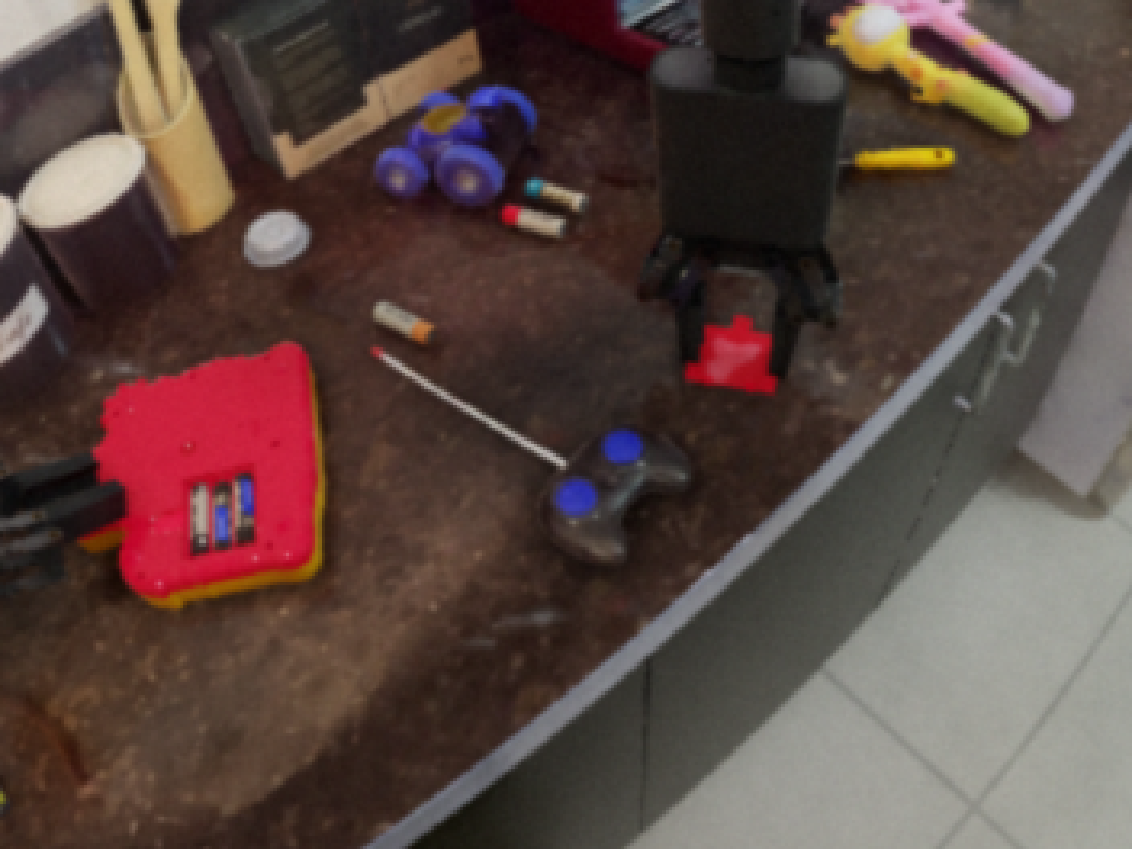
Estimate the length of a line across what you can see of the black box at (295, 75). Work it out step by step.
Actual span ≈ 12.1 cm
Endpoints: (235, 100), (366, 48)
Span in the image = sqrt((366 - 235)^2 + (100 - 48)^2) = 141 px
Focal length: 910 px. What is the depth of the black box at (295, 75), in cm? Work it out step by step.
Depth = focal length * actual span / span in the image = 910 * 12.1 / 141 = 78.1 cm
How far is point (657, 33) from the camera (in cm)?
76.4
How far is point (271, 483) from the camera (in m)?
0.532
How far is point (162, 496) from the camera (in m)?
0.541
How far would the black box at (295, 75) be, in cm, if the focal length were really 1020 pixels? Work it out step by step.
Depth = focal length * actual span / span in the image = 1020 * 12.1 / 141 = 87.5 cm
